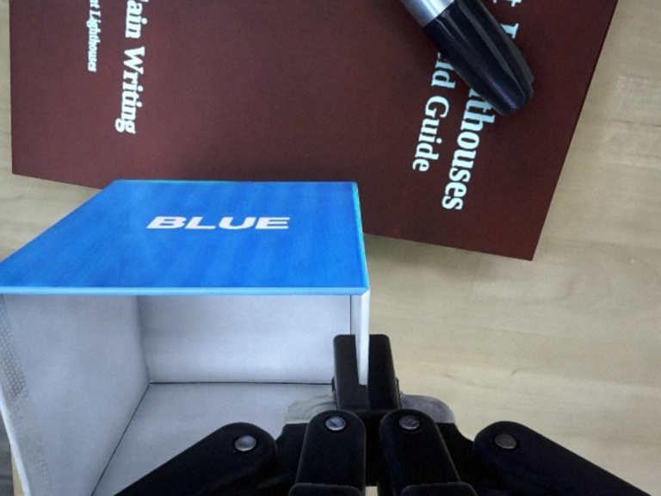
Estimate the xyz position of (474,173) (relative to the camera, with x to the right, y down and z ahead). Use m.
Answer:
(0.065, -0.033, 0.252)

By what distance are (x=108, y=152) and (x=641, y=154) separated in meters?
0.261

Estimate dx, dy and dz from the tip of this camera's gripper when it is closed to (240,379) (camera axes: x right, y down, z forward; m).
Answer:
(-0.047, 0.023, 0.078)

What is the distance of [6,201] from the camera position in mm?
292

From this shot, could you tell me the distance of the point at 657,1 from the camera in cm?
26.3

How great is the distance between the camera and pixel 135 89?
0.237m

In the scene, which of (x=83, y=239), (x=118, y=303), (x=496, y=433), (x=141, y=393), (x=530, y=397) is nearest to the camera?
(x=496, y=433)

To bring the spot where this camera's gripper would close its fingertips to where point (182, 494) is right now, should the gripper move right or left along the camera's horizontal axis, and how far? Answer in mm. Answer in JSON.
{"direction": "left", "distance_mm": 34}

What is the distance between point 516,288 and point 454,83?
13.0cm

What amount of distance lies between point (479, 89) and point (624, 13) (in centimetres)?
10.1

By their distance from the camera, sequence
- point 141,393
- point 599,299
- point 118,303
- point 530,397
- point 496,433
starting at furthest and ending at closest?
point 530,397, point 599,299, point 141,393, point 118,303, point 496,433

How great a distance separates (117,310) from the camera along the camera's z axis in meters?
0.205

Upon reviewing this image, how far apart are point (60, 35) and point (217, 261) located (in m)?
0.152

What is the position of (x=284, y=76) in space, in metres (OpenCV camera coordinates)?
(-0.019, -0.072, 0.236)

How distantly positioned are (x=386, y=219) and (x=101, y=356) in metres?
0.134

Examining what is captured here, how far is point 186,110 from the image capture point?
0.789 feet

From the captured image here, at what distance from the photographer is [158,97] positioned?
23.8 cm

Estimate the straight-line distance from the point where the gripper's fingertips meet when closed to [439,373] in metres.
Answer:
0.183

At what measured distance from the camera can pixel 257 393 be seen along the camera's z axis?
23.3 centimetres

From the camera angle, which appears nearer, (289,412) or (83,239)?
(289,412)

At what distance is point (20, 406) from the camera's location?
14.2 centimetres

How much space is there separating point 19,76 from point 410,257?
0.665 ft

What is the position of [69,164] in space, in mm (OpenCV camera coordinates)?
(-116, -37, 248)

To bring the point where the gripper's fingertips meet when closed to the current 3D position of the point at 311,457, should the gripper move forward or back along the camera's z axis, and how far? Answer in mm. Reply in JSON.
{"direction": "back", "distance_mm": 56}

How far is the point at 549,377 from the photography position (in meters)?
0.333

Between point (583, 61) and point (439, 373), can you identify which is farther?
point (439, 373)
